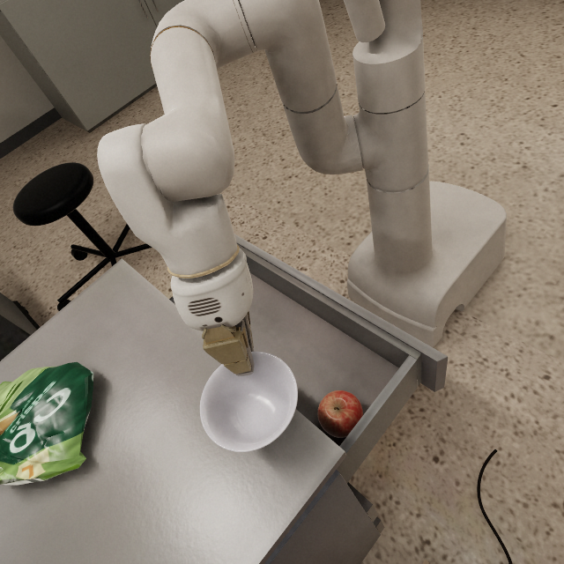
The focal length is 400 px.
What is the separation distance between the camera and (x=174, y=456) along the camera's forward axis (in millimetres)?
557

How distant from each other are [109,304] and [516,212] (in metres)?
1.561

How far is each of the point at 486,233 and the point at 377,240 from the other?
0.395 meters

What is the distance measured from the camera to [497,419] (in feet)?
3.905

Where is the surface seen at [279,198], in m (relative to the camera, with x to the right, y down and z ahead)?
(-0.011, -0.425, 2.053)

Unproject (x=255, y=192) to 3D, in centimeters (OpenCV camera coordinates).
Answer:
(-14.3, -47.5, 213.7)

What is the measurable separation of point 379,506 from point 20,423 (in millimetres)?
960

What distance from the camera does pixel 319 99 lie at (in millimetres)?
742

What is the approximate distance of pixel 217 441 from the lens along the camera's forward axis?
1.508 feet

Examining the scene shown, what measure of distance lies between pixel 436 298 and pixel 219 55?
929 millimetres

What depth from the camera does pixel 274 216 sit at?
78.11 inches

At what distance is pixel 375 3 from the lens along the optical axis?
0.682 metres

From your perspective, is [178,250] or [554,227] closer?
[178,250]

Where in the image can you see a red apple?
(346,416)

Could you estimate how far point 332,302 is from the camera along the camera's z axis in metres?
0.810

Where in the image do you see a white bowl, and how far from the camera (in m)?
[226, 408], 0.520 m

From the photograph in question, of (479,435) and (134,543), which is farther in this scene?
(479,435)

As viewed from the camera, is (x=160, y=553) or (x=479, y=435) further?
(x=479, y=435)

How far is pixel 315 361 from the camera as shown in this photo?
83.6 centimetres
